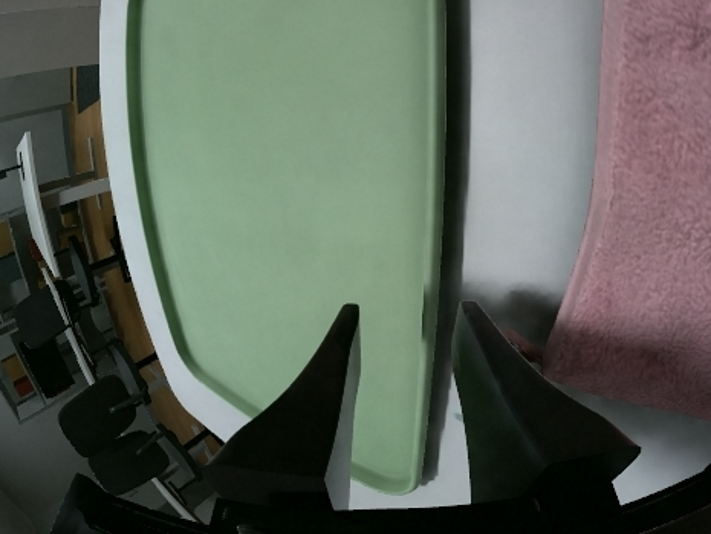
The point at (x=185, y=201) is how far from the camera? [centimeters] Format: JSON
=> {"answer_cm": 23.6}
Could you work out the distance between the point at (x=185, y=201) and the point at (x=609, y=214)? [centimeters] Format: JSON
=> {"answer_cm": 24.9}
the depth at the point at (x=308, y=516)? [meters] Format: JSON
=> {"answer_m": 0.047}
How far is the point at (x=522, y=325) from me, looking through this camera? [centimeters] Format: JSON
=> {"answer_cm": 13.0}
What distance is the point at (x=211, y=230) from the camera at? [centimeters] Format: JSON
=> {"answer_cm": 22.6}
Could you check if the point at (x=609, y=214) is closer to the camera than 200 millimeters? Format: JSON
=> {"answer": true}
